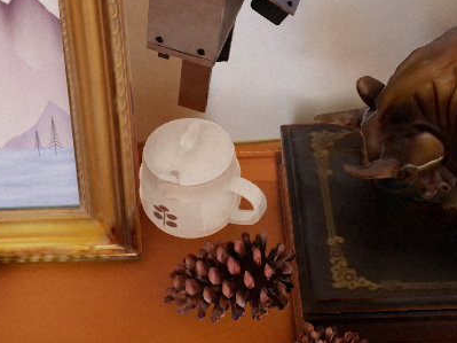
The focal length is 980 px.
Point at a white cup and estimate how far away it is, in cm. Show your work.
Location: (184, 213)
Opposite edges: (139, 194), (259, 188)
Size in pixels = sqrt((259 - 139)^2 + (194 - 188)^2) = 120 px
Physical size ≈ 10.3 cm
Depth = focal length * physical size / size in pixels = 980 * 10.3 / 120 = 84.1 cm
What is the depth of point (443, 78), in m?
0.683
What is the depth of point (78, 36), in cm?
74.6
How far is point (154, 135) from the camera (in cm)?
83.3
